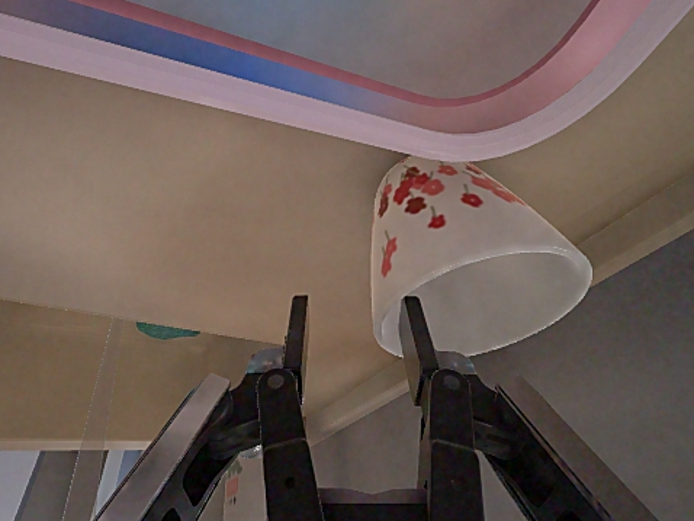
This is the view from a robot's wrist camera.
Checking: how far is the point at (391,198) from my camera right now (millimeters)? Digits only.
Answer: 165
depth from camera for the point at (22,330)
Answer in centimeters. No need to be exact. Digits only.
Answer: 49
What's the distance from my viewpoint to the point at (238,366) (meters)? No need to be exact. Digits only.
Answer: 0.49
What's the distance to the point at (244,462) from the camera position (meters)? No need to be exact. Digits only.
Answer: 0.55
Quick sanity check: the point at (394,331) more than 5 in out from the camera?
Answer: yep
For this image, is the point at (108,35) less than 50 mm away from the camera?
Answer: nope
